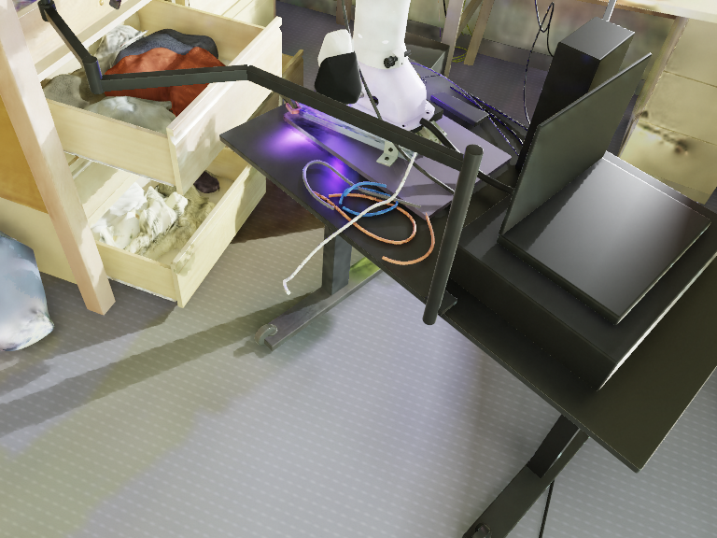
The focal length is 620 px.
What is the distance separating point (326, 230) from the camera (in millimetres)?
1838

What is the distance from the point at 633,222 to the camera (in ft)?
3.802

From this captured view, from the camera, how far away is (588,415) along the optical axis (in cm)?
101.1

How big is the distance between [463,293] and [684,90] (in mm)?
1665

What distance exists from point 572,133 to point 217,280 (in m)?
1.354

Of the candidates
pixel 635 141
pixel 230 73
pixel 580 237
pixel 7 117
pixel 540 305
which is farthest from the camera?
pixel 635 141

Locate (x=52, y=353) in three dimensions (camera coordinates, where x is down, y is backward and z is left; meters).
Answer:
(0.252, -1.842, 0.914)

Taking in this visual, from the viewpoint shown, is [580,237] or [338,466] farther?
[338,466]

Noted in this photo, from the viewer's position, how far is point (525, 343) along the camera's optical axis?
109.6 cm

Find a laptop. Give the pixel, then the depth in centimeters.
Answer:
(558,205), 117.3 centimeters

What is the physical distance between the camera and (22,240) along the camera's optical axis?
1.939m

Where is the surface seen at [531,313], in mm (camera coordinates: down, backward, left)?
(76, -1058, -297)

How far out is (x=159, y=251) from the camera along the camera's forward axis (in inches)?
79.96

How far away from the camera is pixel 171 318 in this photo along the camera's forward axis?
6.427 ft

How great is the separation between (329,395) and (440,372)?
0.355 meters

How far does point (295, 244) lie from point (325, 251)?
1.100ft

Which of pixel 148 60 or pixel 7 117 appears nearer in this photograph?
pixel 7 117

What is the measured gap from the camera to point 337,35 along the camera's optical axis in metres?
1.050
